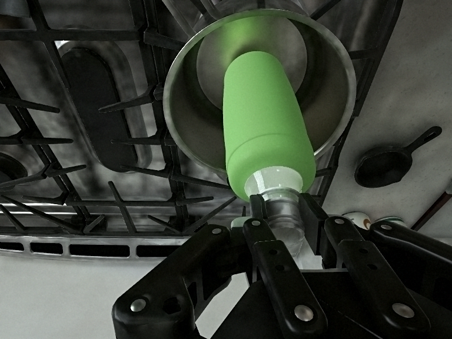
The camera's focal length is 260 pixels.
Do you know how far the fingertips are from the small black pan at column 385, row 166 (m)? Return JSON.
=> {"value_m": 0.411}
